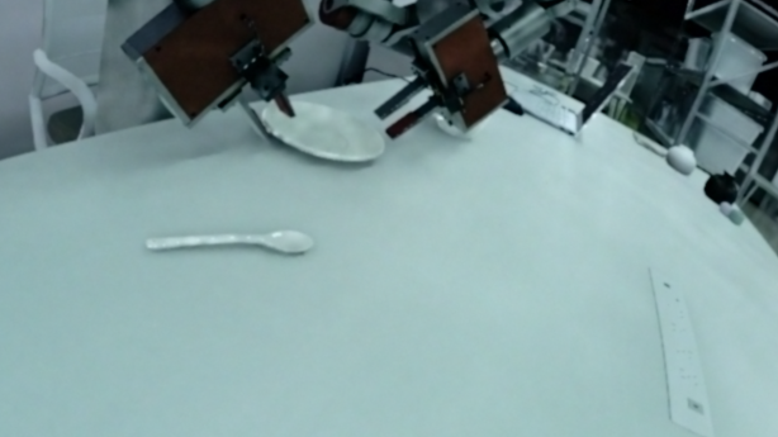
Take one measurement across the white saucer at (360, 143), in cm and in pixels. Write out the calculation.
Actual size ≈ 14.6 cm
Edges: (263, 111), (382, 150)
Size in the image = sqrt((382 - 263)^2 + (150 - 111)^2) = 125 px
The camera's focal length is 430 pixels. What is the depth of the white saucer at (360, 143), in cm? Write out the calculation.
Depth = focal length * actual size / size in the image = 430 * 14.6 / 125 = 50.2 cm
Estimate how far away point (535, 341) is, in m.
0.30
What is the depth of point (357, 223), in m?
0.38
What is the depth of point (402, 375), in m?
0.24
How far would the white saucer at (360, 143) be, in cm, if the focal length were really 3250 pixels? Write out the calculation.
Depth = focal length * actual size / size in the image = 3250 * 14.6 / 125 = 379.6 cm
